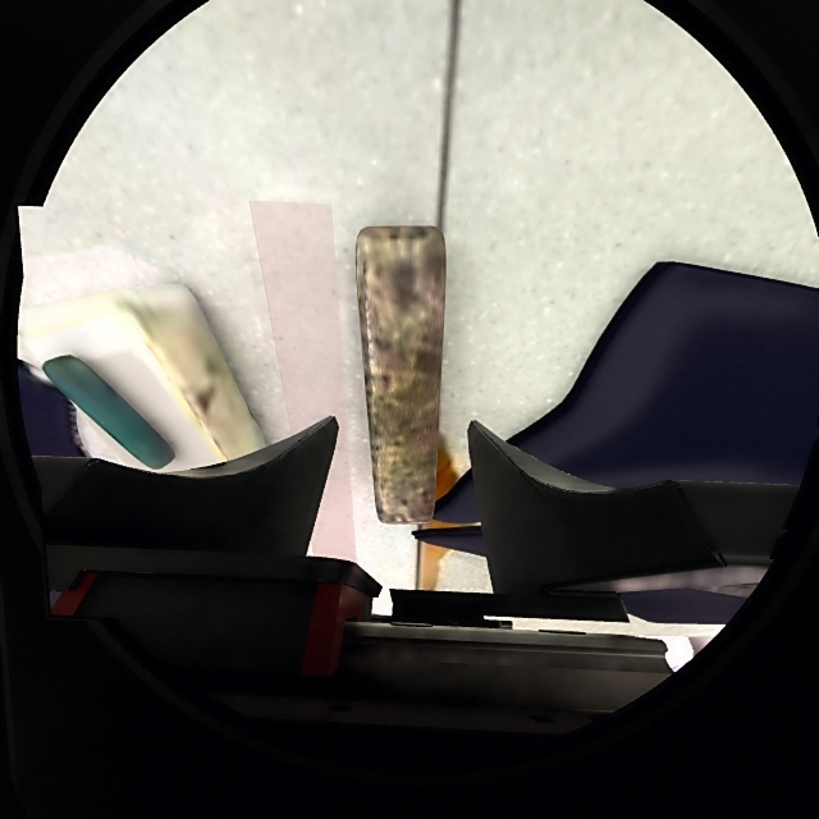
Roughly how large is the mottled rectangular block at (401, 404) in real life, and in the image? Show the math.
Real size ≈ 21.2 cm
Edges: (401, 225), (401, 524)
Apparent size = 524 - 225 = 299 px
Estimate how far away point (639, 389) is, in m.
0.21
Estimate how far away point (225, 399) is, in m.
0.21
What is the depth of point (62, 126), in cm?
1.0
